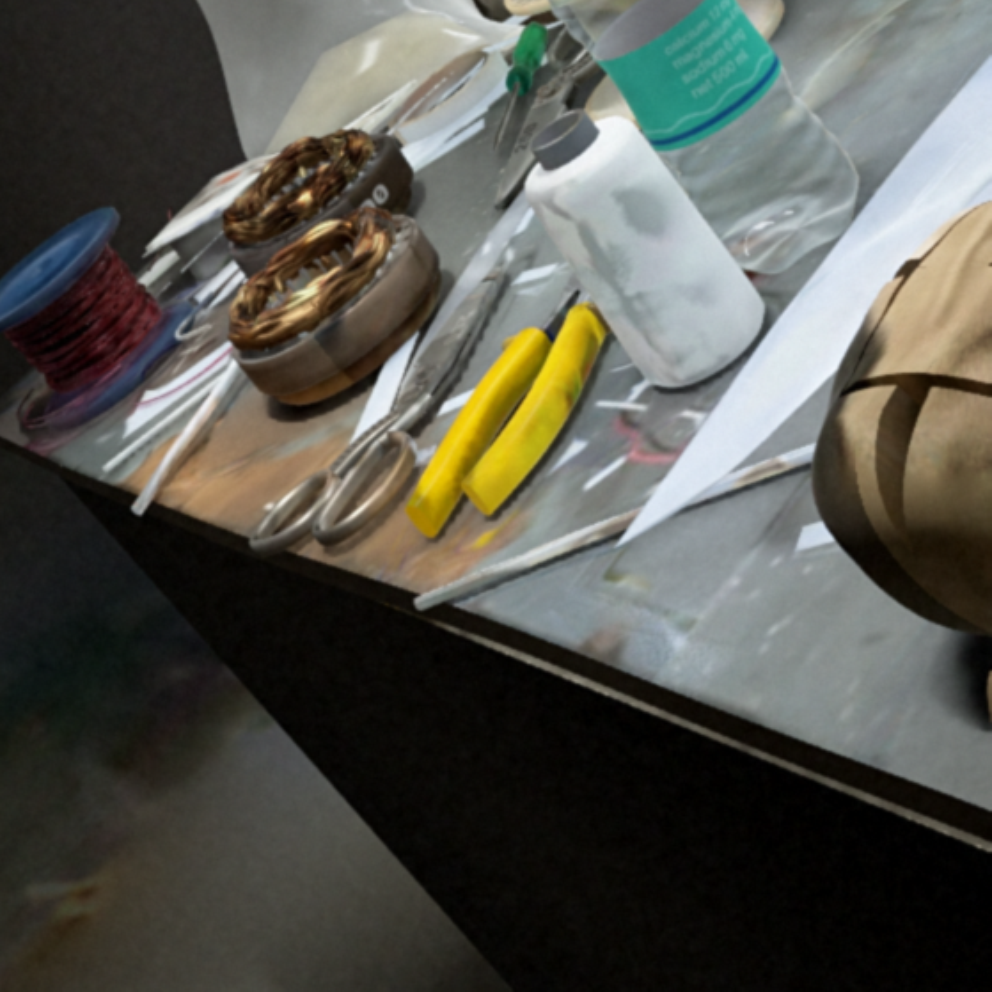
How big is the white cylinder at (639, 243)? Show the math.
Actual size: about 13.0 cm
Edges: (556, 118), (722, 367)
Size in the image = sqrt((722 - 556)^2 + (367 - 118)^2) = 299 px
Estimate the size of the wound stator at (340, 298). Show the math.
Actual size: about 13.3 cm
Edges: (243, 372), (425, 235)
Size in the image = sqrt((425 - 243)^2 + (372 - 235)^2) = 228 px
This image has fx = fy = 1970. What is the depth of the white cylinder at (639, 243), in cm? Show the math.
Depth = focal length * actual size / size in the image = 1970 * 13.0 / 299 = 85.7 cm
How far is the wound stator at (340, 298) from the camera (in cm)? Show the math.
Depth = focal length * actual size / size in the image = 1970 * 13.3 / 228 = 114.9 cm
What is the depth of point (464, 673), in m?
1.001
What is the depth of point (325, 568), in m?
0.985
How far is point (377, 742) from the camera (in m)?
1.396
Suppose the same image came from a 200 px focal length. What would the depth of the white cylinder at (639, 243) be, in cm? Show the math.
Depth = focal length * actual size / size in the image = 200 * 13.0 / 299 = 8.7 cm
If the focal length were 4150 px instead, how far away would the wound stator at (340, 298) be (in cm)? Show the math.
Depth = focal length * actual size / size in the image = 4150 * 13.3 / 228 = 242.1 cm
